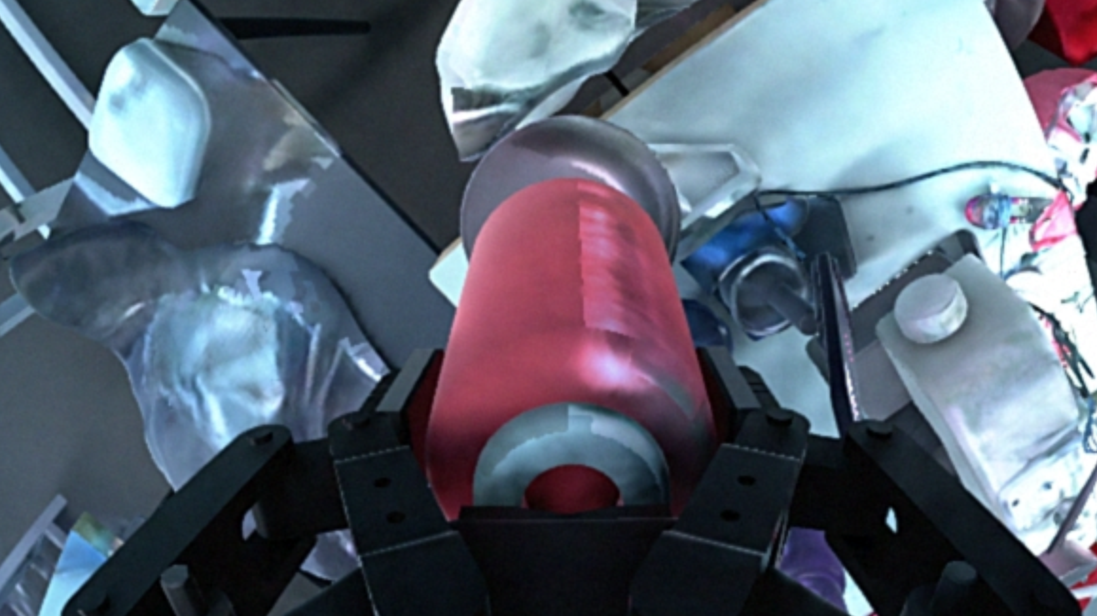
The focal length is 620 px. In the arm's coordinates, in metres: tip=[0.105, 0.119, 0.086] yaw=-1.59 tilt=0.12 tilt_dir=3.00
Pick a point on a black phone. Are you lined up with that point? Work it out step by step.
Black phone: pixel (844, 398)
Spot straight below the gripper: (578, 211)
Error right in the picture ≈ 0.125 m
Error up in the picture ≈ -0.070 m
Picture right, in the arm's axes = (cos(yaw), sin(yaw)) = (cos(-1.59), sin(-1.59)) = (-0.019, -1.000)
Picture up, in the arm's axes = (-sin(yaw), cos(yaw)) = (1.000, -0.019)
Move = error right × picture right + error up × picture up = 0.125 × (-0.019, -1.000) + (-0.070) × (1.000, -0.019) = (-0.072, -0.124) m
Goal = tip + move = (0.105, 0.119) + (-0.072, -0.124) = (0.033, -0.005) m
Distance to move = √((-0.072)² + (-0.124)²) = 0.143 m
Lined up (within 0.02 m)? 0.143 ≥ 0.02, so no
